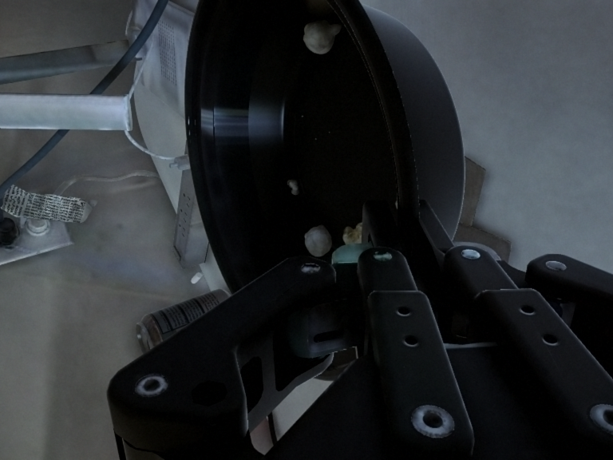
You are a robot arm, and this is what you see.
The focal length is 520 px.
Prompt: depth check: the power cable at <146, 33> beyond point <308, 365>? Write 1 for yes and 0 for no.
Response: 1

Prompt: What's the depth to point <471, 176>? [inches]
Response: About 12.5 in.

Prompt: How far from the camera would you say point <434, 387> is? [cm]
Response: About 8.0 cm.

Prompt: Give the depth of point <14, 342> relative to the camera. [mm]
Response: About 634 mm.

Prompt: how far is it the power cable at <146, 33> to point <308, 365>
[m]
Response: About 0.447 m.

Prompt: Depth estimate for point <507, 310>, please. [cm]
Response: About 9.8 cm.

